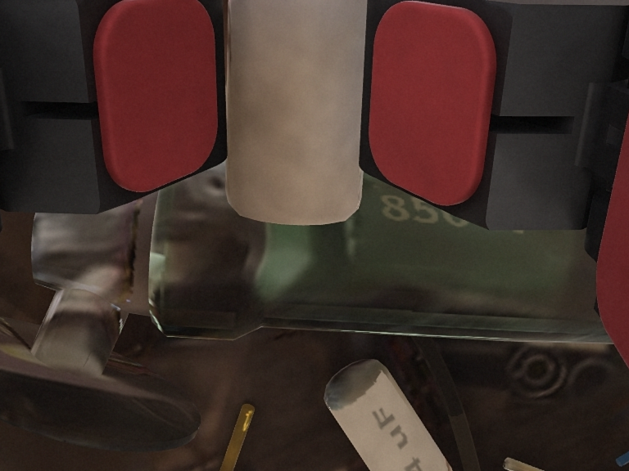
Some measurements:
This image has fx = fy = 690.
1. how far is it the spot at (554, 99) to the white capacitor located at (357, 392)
17.1cm
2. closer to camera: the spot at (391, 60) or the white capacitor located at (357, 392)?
the spot at (391, 60)
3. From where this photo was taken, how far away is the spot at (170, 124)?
13.1cm
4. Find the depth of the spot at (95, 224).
21.4cm
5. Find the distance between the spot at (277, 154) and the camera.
14.7cm
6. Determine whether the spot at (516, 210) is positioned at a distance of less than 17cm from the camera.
yes
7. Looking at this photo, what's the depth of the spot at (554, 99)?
11.3cm
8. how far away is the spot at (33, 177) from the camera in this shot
12.2cm
